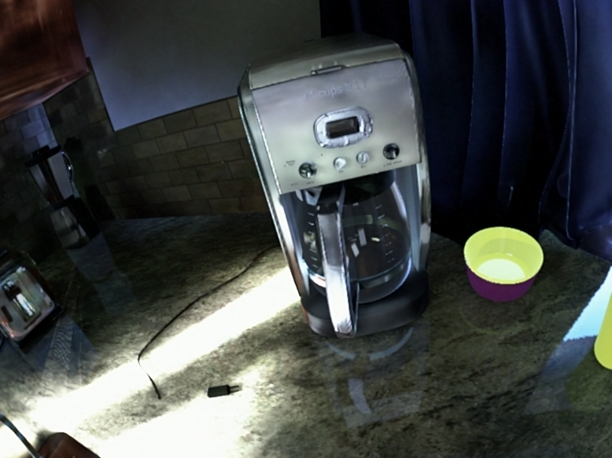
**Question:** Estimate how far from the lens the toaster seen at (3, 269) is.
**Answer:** 48.4 cm

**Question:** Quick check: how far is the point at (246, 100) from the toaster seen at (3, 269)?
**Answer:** 62.3 cm

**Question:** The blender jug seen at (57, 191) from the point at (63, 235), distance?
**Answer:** 15.1 cm

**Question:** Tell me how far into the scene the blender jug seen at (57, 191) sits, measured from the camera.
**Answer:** 81.7 cm

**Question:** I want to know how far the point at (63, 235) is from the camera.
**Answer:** 87.8 cm

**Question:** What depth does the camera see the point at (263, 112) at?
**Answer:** 29.6 cm

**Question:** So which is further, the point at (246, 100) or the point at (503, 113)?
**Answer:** the point at (503, 113)

